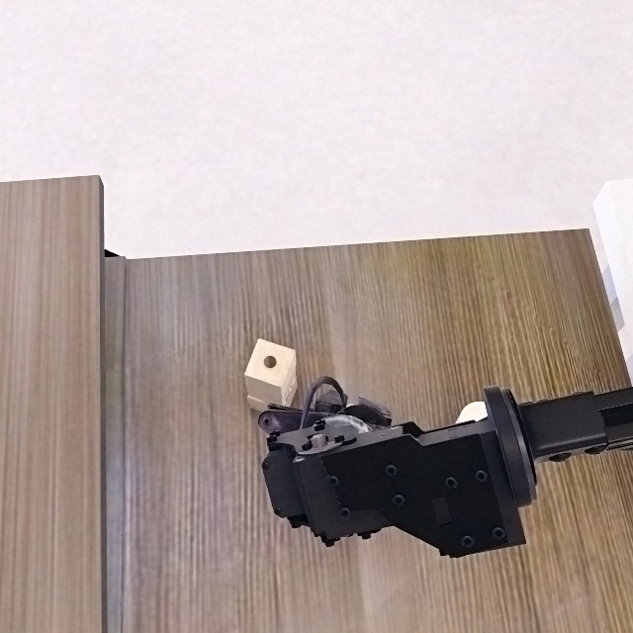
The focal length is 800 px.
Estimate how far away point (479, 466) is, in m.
0.314
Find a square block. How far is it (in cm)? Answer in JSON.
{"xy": [269, 372], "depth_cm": 57.9}
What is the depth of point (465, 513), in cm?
31.6
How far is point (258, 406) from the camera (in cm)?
64.2
